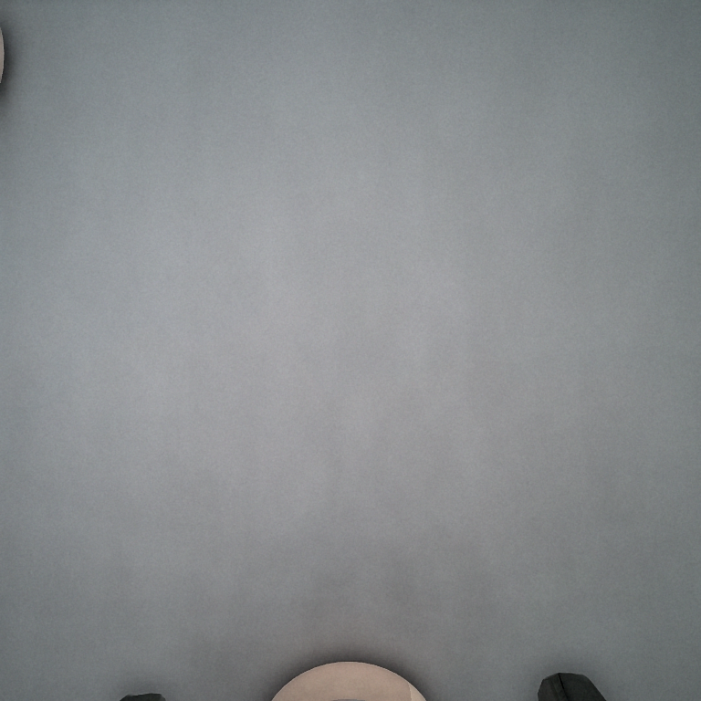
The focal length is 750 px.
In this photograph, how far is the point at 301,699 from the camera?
99 mm

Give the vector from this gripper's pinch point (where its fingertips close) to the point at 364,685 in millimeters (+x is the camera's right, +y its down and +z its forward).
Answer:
(1, -1, 6)

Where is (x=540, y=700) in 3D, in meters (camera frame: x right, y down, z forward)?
(0.023, 0.042, 0.091)

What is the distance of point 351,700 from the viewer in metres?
0.10

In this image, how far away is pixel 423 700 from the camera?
0.10m

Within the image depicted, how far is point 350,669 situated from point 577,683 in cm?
3.1

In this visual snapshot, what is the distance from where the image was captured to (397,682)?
10.3 centimetres

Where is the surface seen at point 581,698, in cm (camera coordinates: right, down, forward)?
(2.6, 3.9, 8.4)

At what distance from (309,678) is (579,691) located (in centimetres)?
3.6

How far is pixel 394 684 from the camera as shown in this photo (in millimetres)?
102

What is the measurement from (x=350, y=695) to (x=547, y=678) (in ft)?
0.08

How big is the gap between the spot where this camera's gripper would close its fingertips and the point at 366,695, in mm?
5

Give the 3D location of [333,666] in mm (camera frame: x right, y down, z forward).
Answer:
(-2, 43, 104)

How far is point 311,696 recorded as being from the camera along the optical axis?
0.322ft

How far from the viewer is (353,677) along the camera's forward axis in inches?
3.96

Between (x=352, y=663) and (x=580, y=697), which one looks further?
(x=352, y=663)

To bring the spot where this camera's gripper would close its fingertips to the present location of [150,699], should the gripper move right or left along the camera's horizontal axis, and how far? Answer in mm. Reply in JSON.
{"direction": "left", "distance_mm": 24}

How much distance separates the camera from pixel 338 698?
0.10m

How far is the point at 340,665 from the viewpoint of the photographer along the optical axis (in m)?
0.10
